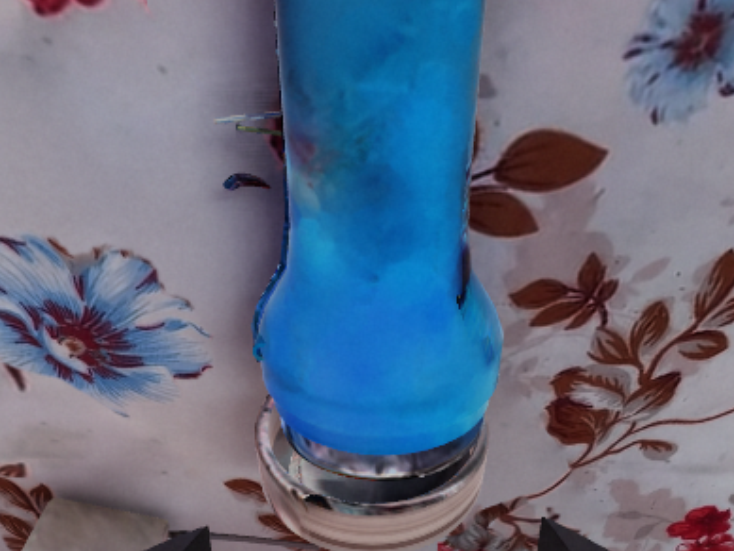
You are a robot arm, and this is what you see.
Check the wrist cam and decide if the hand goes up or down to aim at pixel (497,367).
Pointing the TCP at pixel (497,367) means moving it in the image up.
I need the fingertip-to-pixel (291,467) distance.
Pixel (291,467) lies roughly 31 mm from the fingertips.
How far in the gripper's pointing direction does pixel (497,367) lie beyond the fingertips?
The approach-axis offset between the TCP and pixel (497,367) is 11 mm.
